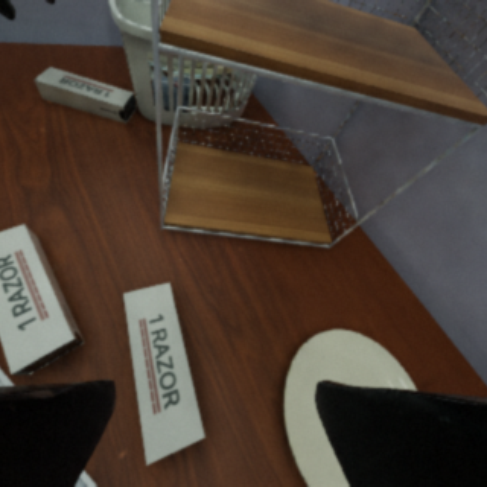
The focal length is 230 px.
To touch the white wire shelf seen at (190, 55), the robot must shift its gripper 0.02 meters to the left, 0.17 meters up and 0.12 meters forward.
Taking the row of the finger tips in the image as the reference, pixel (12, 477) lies below it.
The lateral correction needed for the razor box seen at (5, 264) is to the left.
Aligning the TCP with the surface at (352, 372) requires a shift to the right.
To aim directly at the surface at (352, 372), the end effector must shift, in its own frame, down.
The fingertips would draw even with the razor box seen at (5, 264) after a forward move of 0.17 meters.
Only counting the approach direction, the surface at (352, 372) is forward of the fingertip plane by 0.19 meters.
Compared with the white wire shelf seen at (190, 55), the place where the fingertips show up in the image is lower.
